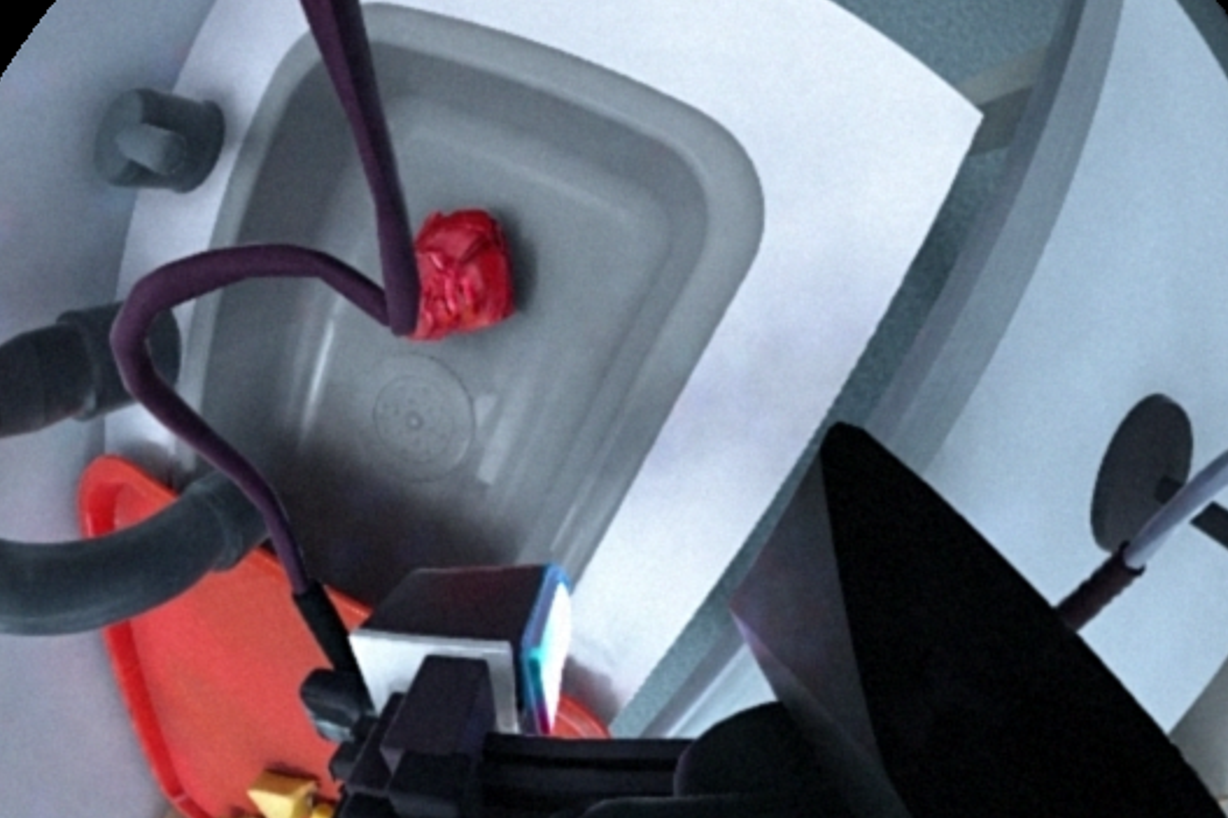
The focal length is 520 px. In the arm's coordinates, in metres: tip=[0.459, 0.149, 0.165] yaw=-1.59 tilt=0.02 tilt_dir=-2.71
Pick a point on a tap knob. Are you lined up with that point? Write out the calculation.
Tap knob: pixel (168, 157)
Where the gripper would land: (666, 468)
Error right in the picture ≈ -0.135 m
Error up in the picture ≈ 0.109 m
Picture right, in the arm's axes = (cos(yaw), sin(yaw)) = (cos(-1.59), sin(-1.59)) = (-0.019, -1.000)
Picture up, in the arm's axes = (-sin(yaw), cos(yaw)) = (1.000, -0.019)
Move = error right · picture right + error up · picture up = -0.135 · (-0.019, -1.000) + 0.109 · (1.000, -0.019) = (0.112, 0.133) m
Target = tip + move = (0.459, 0.149) + (0.112, 0.133) = (0.571, 0.282) m
Length of the move = √(0.112² + 0.133²) = 0.174 m
Lined up (within 0.02 m)? 0.174 ≥ 0.02, so no
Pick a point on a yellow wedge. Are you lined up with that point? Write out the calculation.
Yellow wedge: pixel (294, 791)
Where the gripper would land: (666, 468)
Error right in the picture ≈ -0.210 m
Error up in the picture ≈ -0.192 m
Picture right, in the arm's axes = (cos(yaw), sin(yaw)) = (cos(-1.59), sin(-1.59)) = (-0.019, -1.000)
Picture up, in the arm's axes = (-sin(yaw), cos(yaw)) = (1.000, -0.019)
Move = error right · picture right + error up · picture up = -0.210 · (-0.019, -1.000) + (-0.192) · (1.000, -0.019) = (-0.188, 0.214) m
Target = tip + move = (0.459, 0.149) + (-0.188, 0.214) = (0.271, 0.363) m
Length of the move = √((-0.188)² + 0.214²) = 0.285 m
Lined up (within 0.02 m)? 0.285 ≥ 0.02, so no
